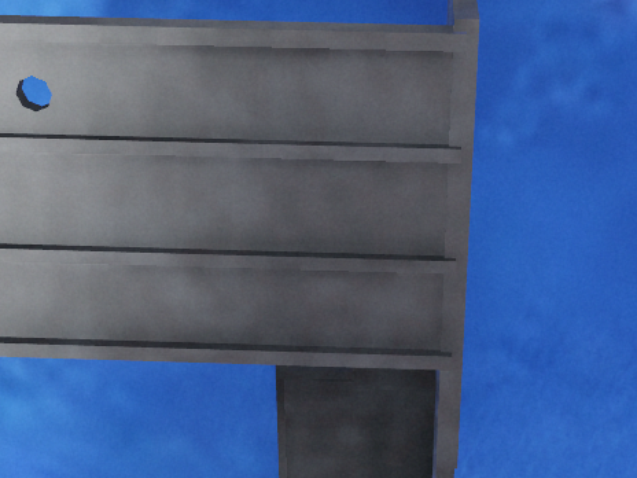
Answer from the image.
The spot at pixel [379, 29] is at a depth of 3.7 inches.
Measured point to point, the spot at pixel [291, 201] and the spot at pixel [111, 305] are 0.8 inches apart.
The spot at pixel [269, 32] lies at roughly 3.7 inches from the camera.
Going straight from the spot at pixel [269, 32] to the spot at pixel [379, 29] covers 0.3 inches.
